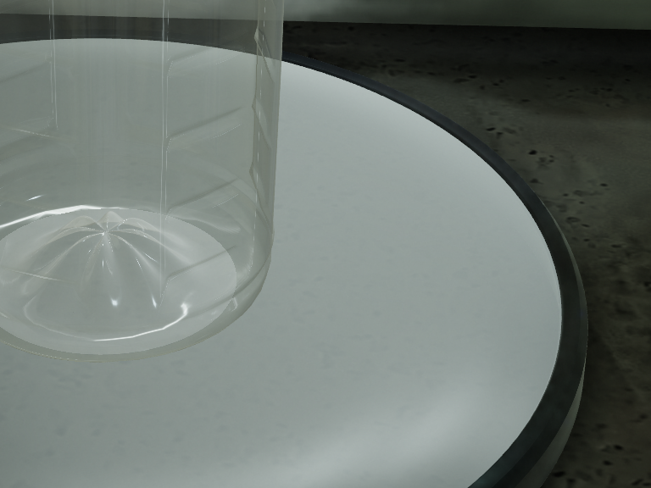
Estimate depth: pixel x=627, y=154. No need to be exact. Answer in a sentence. Measured from the camera, pixel x=627, y=154 is 63 cm away.
What depth would a depth sensor at the camera report for pixel x=521, y=153? No need to be exact. Answer in a sentence. Measured from the camera, pixel x=521, y=153 is 62 cm away.
So how far away from us is pixel x=329, y=26 in this picture? No need to be exact. Answer in a sentence. The camera sees pixel x=329, y=26 at a depth of 69 cm.
What's the depth of pixel x=634, y=229 in this frame? No need to be exact. Answer in a sentence. The range from the camera to pixel x=634, y=229 is 59 cm.
Depth estimate for pixel x=329, y=30, please. No need to be exact. Answer in a sentence. Looking through the camera, pixel x=329, y=30 is about 69 cm away.
Find which of pixel x=619, y=231 and pixel x=446, y=34 lies farther from the camera. Answer in a sentence. Of pixel x=619, y=231 and pixel x=446, y=34, the one sitting further away is pixel x=446, y=34.
Estimate how far pixel x=634, y=229 lies from pixel x=446, y=34 in the physical scene. No need to be exact. Answer in a sentence. The actual distance between pixel x=446, y=34 and pixel x=634, y=229 is close to 13 cm.
